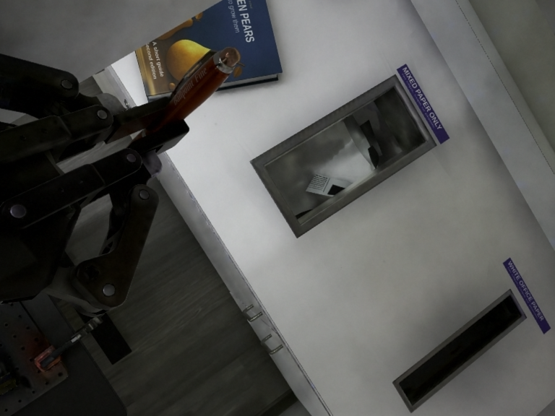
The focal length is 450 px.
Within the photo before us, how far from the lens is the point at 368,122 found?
1048mm

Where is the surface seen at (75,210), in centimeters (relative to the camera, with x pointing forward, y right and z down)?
(19.2, -8.6, 0.1)

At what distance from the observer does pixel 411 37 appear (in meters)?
0.903

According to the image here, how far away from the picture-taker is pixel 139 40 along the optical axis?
298mm

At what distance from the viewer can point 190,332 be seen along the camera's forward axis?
160.5 centimetres

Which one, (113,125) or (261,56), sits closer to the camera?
(113,125)

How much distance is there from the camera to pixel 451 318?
88.0 centimetres

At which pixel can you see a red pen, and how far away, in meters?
[214,66], 0.202 meters

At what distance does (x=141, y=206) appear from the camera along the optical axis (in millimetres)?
206

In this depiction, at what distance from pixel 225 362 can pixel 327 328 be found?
36.14 inches

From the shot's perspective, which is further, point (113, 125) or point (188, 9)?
point (188, 9)

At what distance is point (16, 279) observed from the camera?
16.6cm

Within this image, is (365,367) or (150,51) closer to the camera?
(150,51)

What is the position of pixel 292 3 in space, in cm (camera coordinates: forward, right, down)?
(84.8, 2.8, -38.6)

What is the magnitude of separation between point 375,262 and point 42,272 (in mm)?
737

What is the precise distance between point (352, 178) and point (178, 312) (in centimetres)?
90.5

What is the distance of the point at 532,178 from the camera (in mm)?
891

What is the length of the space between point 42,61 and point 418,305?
0.786m
